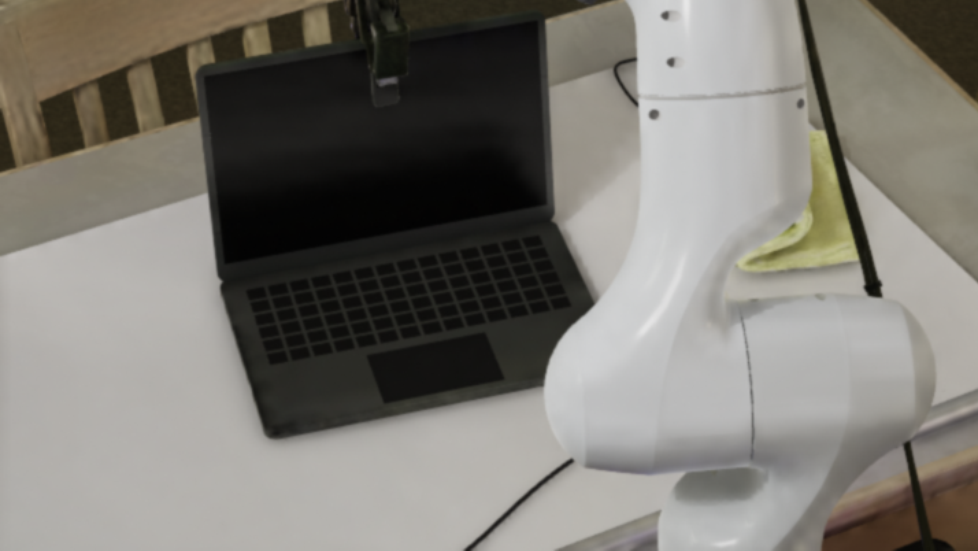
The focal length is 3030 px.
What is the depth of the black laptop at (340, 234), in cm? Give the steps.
Actual span ≈ 30.7 cm
Edges: (215, 256), (554, 197)
Span in the image = √((554 - 215)² + (256 - 197)²) = 344 px
Depth = focal length × actual span / span in the image = 3030 × 30.7 / 344 = 270.4 cm
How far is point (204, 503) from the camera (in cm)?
243.3
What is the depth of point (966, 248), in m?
2.734
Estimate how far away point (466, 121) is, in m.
2.661
